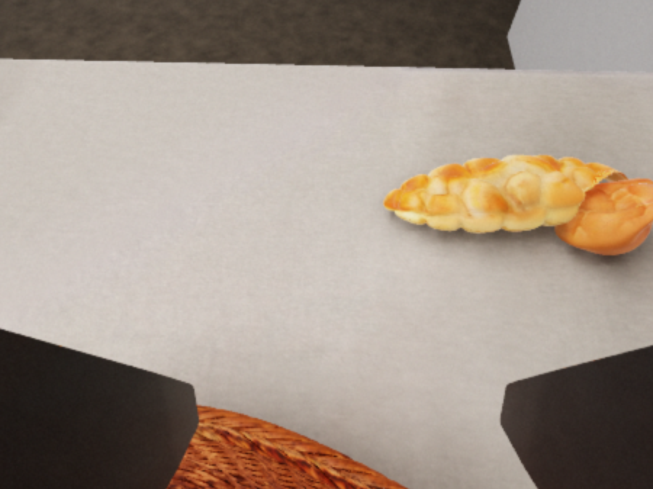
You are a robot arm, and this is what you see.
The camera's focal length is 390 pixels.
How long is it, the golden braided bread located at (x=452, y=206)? 16.2 cm
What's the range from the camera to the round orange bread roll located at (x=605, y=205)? 30.4 cm
